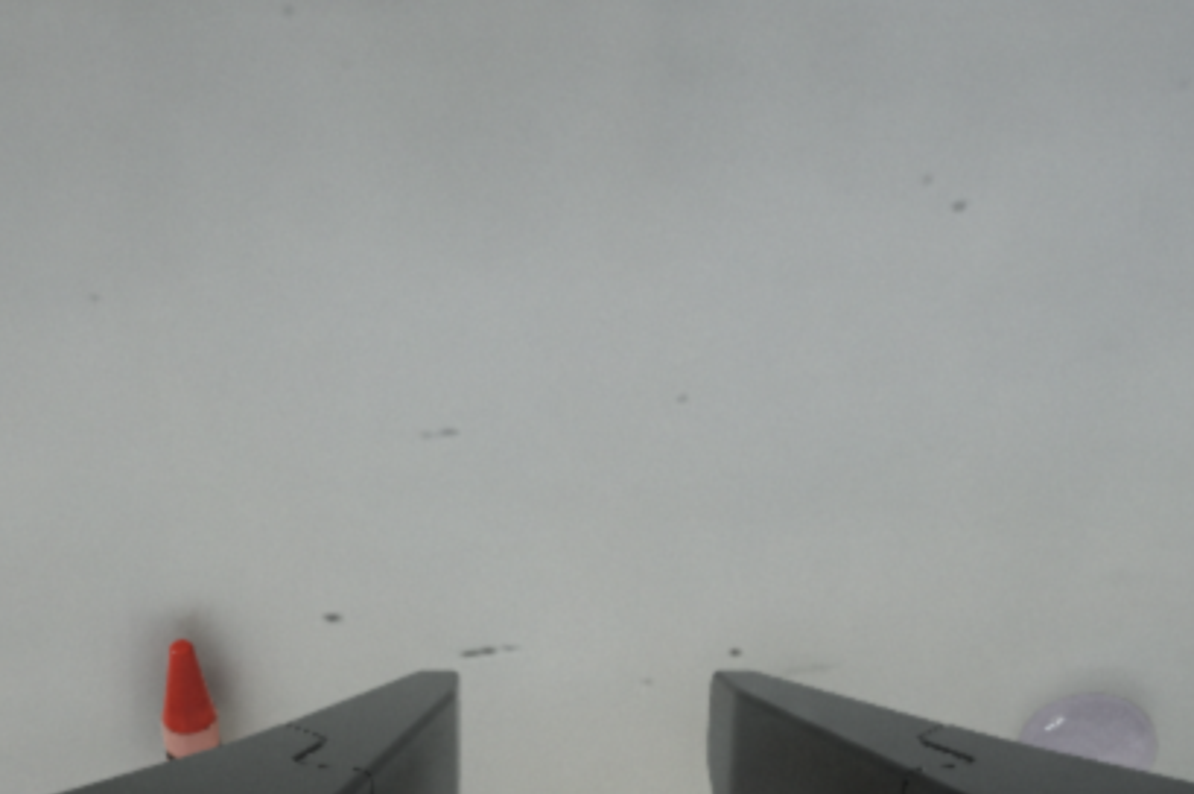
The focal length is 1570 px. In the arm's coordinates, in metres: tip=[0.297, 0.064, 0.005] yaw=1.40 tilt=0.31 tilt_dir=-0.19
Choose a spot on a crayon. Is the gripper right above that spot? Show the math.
Crayon: pixel (185, 704)
Spot straight below the gripper: (566, 415)
Offset right in the image: about -0.050 m
Offset up in the image: about -0.044 m
Image right, in the arm's axes = (cos(yaw), sin(yaw)) = (cos(1.40), sin(1.40)) = (0.170, 0.985)
Image up, in the arm's axes = (-sin(yaw), cos(yaw)) = (-0.985, 0.170)
Move = offset right * image right + offset up * image up = -0.050 * (0.170, 0.985) + (-0.044) * (-0.985, 0.170) = (0.035, -0.057) m
Target = tip + move = (0.297, 0.064) + (0.035, -0.057) = (0.332, 0.007) m
Length of the move = sqrt(0.035^2 + (-0.057)^2) = 0.067 m
Lined up (within 0.02 m)? 0.067 >= 0.02, so no
